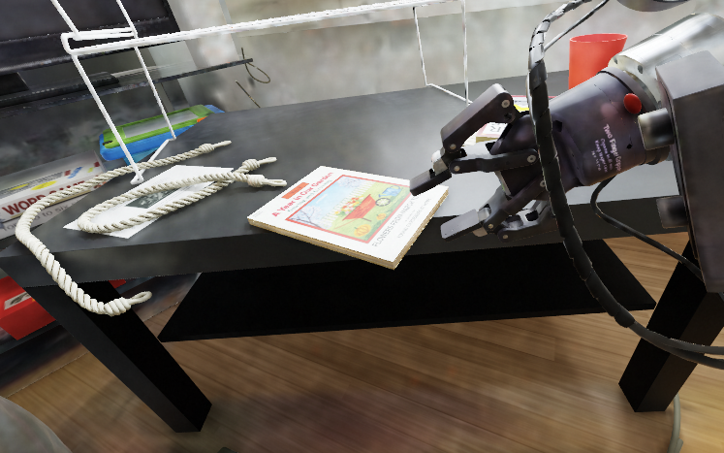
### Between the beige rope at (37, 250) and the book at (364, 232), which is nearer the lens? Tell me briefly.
The book, it seems.

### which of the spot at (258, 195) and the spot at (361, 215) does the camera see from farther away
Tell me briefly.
The spot at (258, 195) is further away.

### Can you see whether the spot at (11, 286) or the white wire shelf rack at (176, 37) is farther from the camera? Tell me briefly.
The spot at (11, 286) is the more distant one.

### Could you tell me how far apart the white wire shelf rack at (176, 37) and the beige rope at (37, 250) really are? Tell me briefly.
Best guess: 299mm.

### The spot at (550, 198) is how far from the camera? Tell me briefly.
Approximately 158mm.

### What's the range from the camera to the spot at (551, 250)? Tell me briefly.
Maybe 572mm.

